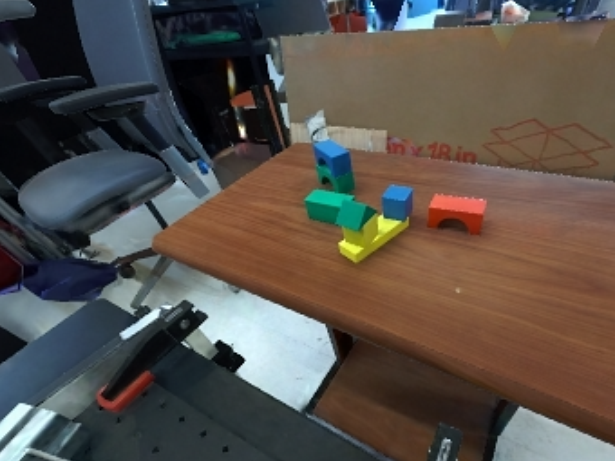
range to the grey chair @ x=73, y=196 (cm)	109.0
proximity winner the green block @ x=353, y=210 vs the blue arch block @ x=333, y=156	green block
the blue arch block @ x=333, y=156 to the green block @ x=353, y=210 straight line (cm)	13.5
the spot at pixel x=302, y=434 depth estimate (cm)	22.5
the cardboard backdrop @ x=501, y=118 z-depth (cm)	42.4
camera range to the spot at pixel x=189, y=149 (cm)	127.6
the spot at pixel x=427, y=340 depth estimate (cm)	23.3
